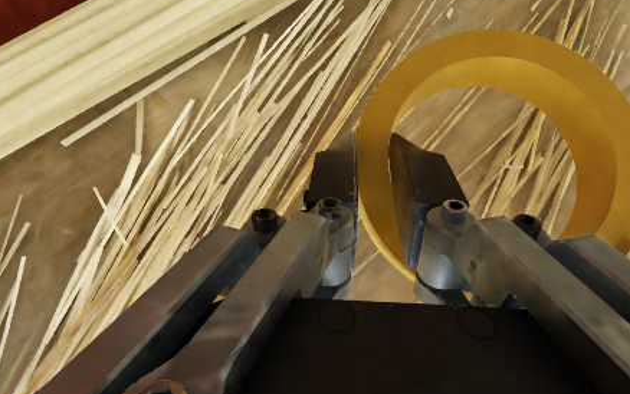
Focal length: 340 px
Query: Looking at this photo, is the spot at pixel <527, 97> or the spot at pixel <299, 137> farther from where the picture was taken?
1: the spot at pixel <299, 137> 2: the spot at pixel <527, 97>
Result: 1
Query: If you measured from the camera, would the spot at pixel <110, 76> or the spot at pixel <623, 171> be closer?
1: the spot at pixel <623, 171> 2: the spot at pixel <110, 76>
Result: 1
Query: Estimate depth: the spot at pixel <111, 318>.
1: 10.0 centimeters 2: 84.7 centimeters 3: 20.4 centimeters 4: 41.5 centimeters
Result: 3
Query: What depth does the camera see the spot at pixel <72, 102> at?
1: 22.6 centimeters 2: 40.6 centimeters
Result: 1
